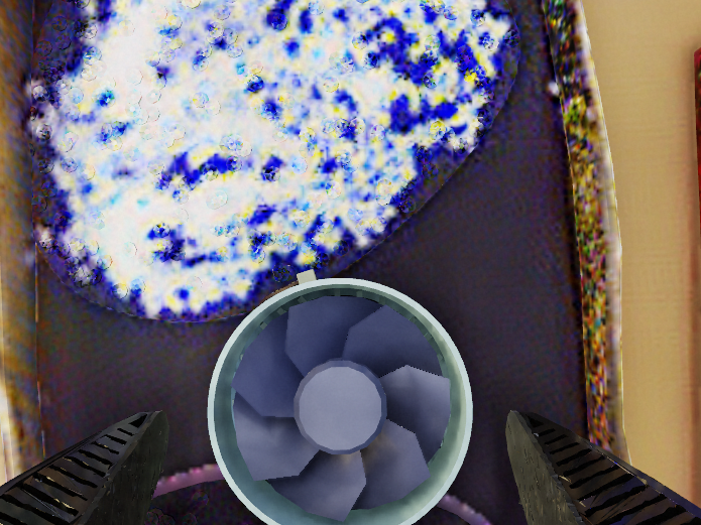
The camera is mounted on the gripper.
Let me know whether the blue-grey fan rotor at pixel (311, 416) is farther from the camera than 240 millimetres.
no
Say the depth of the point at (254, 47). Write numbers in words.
one hundred sixty-two millimetres
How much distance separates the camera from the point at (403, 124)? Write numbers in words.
one hundred sixty-two millimetres
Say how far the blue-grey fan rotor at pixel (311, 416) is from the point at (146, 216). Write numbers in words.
seventy-one millimetres
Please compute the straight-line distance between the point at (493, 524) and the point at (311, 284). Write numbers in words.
eighty-six millimetres
